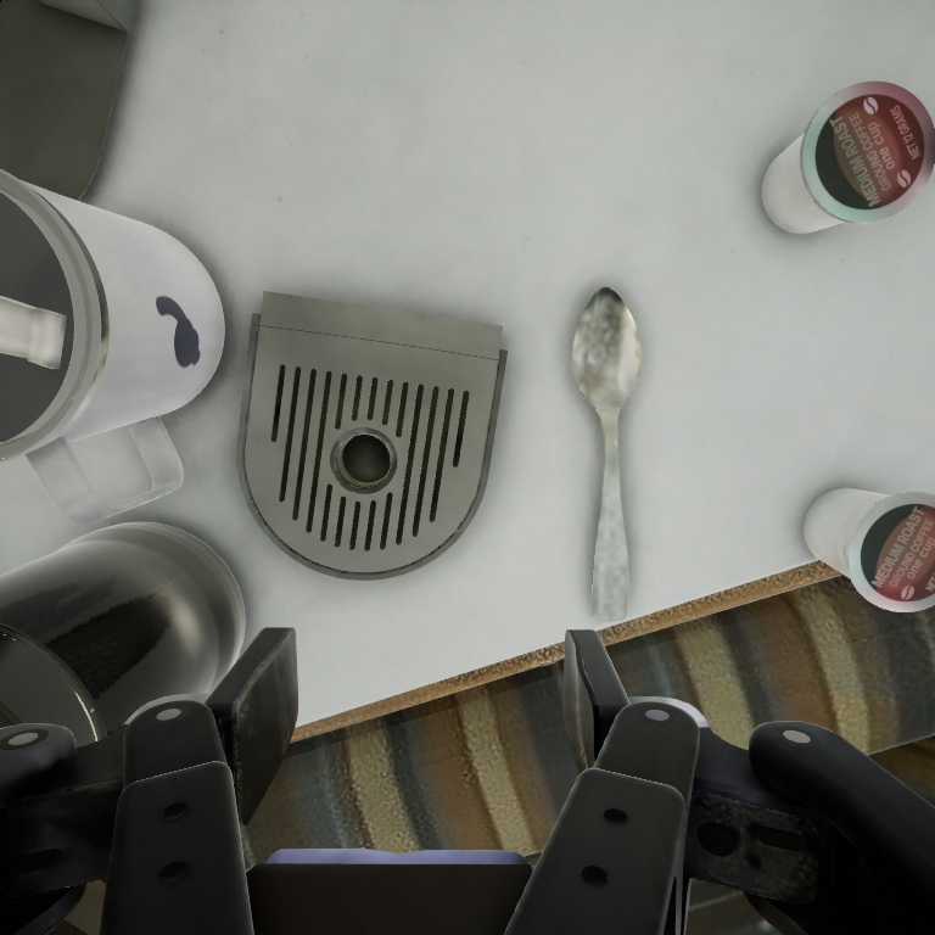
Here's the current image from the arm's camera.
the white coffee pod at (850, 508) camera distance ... 27 centimetres
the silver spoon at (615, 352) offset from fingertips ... 7 centimetres to the right, then 8 centimetres up, then 15 centimetres forward
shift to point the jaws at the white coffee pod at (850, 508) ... 17 centimetres to the right, then 1 centimetre up
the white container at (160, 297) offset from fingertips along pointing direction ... 10 centimetres
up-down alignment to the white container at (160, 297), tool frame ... 9 centimetres up
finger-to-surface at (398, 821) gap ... 28 centimetres
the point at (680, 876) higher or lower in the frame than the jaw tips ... lower
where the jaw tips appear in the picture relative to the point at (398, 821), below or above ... above
